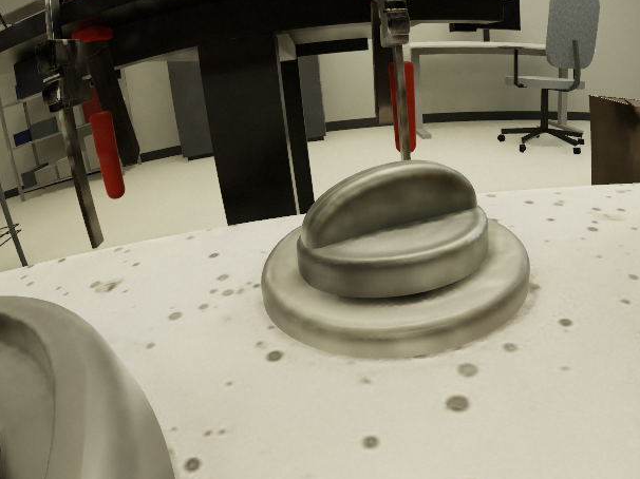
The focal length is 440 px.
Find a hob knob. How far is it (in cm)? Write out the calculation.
Location: (420, 235)
Edges: (297, 238), (487, 219)
Span in pixels = √((487 − 297)² + (238 − 219)²) = 191 px
True span ≈ 3.5 cm
Depth = focal length × true span ÷ span in pixels = 440 × 3.5 ÷ 191 = 8.1 cm
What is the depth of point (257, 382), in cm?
6.3
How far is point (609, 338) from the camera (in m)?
0.066
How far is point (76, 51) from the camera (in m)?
0.255
